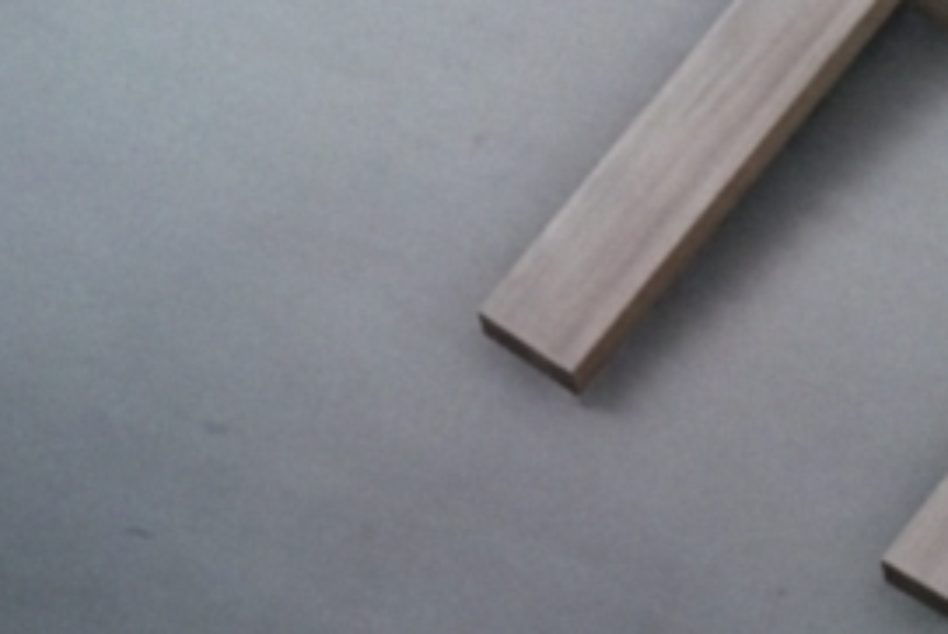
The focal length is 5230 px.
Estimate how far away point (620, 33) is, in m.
0.76
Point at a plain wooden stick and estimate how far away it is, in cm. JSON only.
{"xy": [652, 229], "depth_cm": 72.7}
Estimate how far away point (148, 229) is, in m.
0.75
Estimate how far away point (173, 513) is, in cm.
71.9
